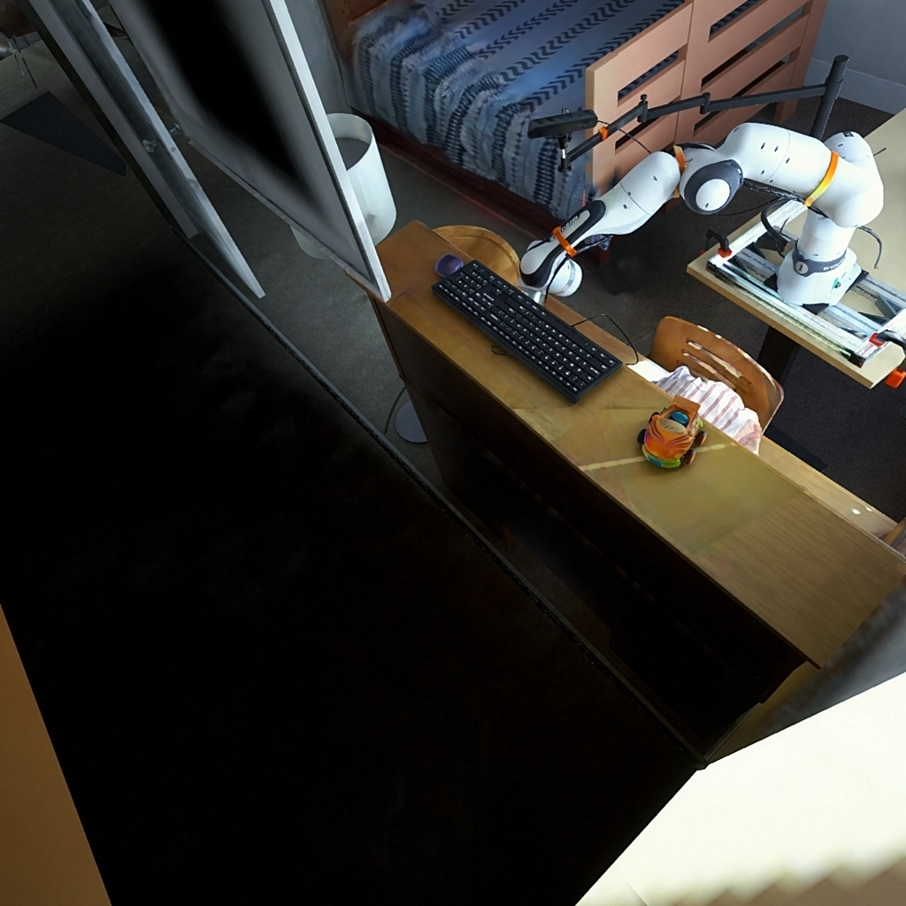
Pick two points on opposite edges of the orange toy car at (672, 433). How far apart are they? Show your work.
Real span ≈ 12.5 cm
Endpoints: (655, 463), (693, 400)
Span in pixels = √((693 - 655)² + (463 - 400)²) = 74 px
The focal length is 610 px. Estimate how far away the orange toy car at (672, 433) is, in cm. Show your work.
Depth = focal length × real span / span in pixels = 610 × 12.5 / 74 = 103.0 cm
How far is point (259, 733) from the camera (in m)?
2.076
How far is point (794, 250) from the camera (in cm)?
157.8
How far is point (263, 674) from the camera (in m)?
2.179
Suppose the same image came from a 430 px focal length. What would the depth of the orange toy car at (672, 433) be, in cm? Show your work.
Depth = focal length × real span / span in pixels = 430 × 12.5 / 74 = 72.6 cm
